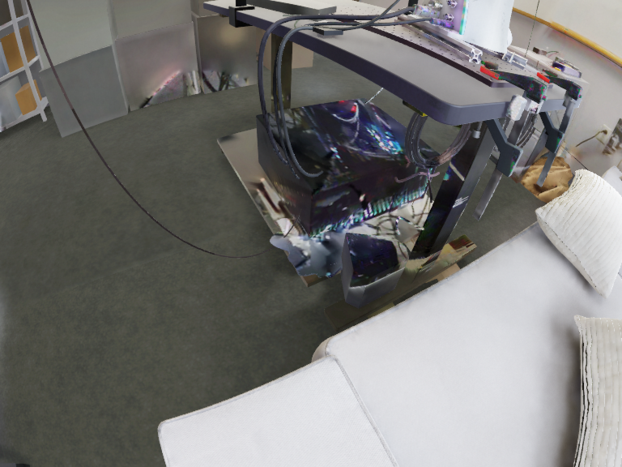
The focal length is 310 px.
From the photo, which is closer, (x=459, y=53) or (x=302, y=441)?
(x=302, y=441)

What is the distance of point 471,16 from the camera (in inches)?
15.81

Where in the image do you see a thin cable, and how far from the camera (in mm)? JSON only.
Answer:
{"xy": [287, 157], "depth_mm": 709}

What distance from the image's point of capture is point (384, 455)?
0.278 m

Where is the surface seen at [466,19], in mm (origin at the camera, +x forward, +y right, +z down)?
(409, 276, -381)

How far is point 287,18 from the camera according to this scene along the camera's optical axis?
0.498 metres

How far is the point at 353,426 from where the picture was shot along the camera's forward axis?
300mm

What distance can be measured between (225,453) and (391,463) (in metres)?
0.185

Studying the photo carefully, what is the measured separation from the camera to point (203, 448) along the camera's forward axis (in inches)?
10.73

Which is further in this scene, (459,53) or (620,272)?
(620,272)

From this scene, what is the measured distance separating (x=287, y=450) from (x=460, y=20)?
0.704 m

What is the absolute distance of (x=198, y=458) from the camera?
0.264 m

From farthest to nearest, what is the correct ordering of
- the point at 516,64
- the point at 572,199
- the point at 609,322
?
the point at 572,199
the point at 516,64
the point at 609,322

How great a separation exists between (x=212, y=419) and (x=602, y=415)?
559mm

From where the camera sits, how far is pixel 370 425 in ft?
0.996

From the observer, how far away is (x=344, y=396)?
326mm

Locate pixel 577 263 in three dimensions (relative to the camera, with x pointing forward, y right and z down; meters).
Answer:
(0.538, 0.632, 0.070)

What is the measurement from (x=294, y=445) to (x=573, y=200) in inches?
30.67
